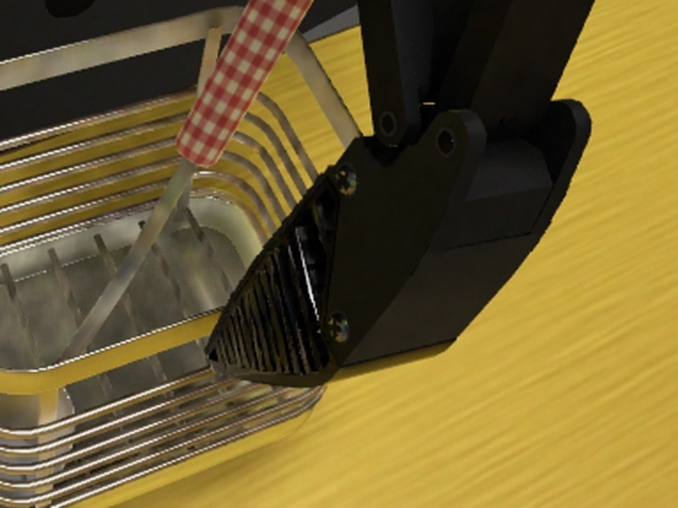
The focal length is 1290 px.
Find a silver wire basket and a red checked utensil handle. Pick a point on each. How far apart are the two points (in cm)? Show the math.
Silver wire basket: pixel (176, 432), depth ≈ 31.0 cm
Red checked utensil handle: pixel (287, 7), depth ≈ 29.8 cm
Difference across the image ≈ 10.5 cm
Depth difference = 31.0 − 29.8 = 1.2 cm
Total distance = √(difference across the image² + depth difference²) = √(10.5² + 1.2²) = 10.6 cm
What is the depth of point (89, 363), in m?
0.26
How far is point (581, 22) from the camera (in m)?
0.19
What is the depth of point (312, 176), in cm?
32.4
